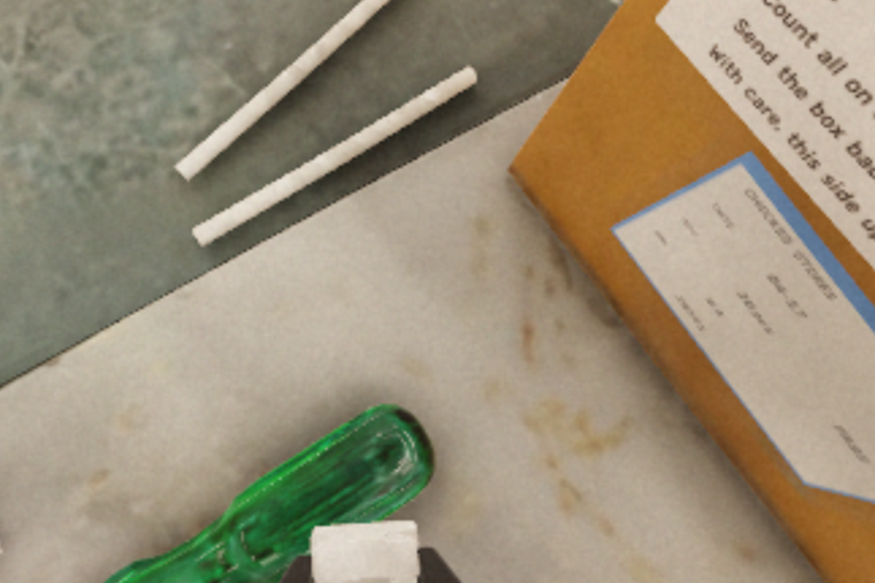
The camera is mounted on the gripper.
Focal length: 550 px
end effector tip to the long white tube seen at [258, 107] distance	13.5 centimeters
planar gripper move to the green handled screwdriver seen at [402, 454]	right by 0.9 centimeters, then up by 0.3 centimeters
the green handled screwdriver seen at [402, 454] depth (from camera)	12.8 centimeters
